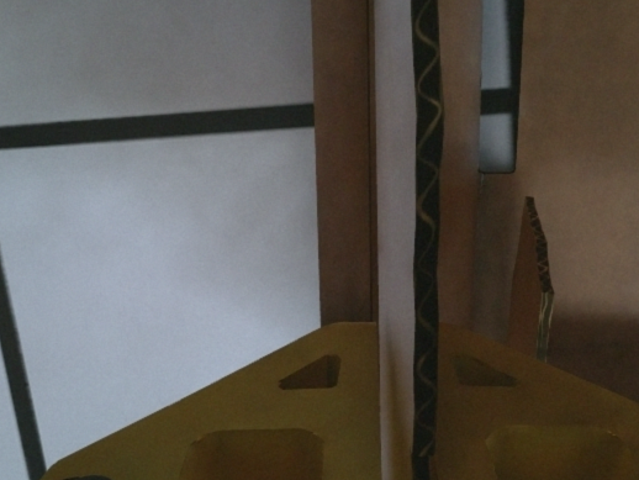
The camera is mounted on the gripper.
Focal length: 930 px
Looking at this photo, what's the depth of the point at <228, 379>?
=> About 0.082 m.
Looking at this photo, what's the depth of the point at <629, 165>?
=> About 0.148 m.
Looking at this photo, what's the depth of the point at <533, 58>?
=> About 0.146 m.
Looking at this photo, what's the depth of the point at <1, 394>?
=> About 0.186 m.
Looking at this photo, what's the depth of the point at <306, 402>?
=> About 0.078 m.
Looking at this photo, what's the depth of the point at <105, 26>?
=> About 0.159 m.
